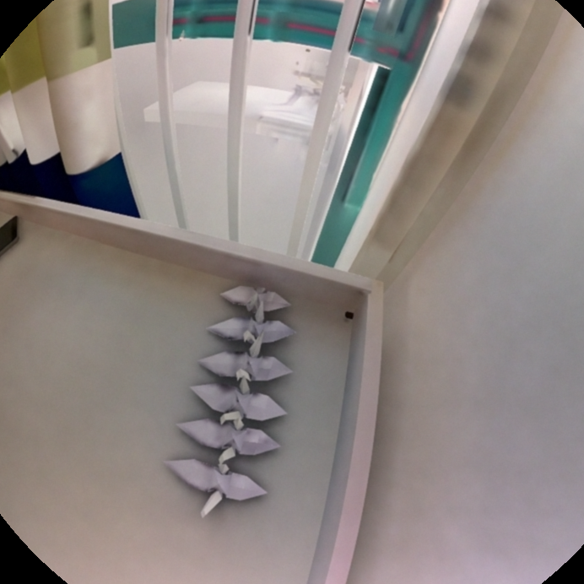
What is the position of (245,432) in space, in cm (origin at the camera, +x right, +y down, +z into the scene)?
(-3.7, 10.7, 17.9)

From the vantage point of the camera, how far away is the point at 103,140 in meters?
0.304

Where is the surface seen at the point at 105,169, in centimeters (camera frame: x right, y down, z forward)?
(-33.1, -21.2, 34.5)

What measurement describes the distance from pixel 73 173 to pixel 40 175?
17.5 centimetres

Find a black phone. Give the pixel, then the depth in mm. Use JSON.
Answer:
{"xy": [13, 232], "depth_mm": 234}

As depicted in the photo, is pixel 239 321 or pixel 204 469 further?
pixel 239 321

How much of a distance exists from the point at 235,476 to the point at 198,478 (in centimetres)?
2.8

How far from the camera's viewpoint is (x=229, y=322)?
231 mm

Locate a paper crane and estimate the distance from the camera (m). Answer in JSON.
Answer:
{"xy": [208, 478], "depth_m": 0.155}

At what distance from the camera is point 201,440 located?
17.2 cm

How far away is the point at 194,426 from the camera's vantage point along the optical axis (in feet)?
0.587

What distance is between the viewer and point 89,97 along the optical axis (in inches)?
8.87

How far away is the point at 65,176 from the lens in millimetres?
382

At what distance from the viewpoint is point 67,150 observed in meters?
0.260

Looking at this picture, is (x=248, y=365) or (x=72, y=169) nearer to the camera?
(x=248, y=365)

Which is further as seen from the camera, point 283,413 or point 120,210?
point 120,210

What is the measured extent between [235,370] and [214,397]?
0.029 m

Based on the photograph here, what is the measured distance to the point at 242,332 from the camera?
224 mm

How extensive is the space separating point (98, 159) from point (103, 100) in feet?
0.340
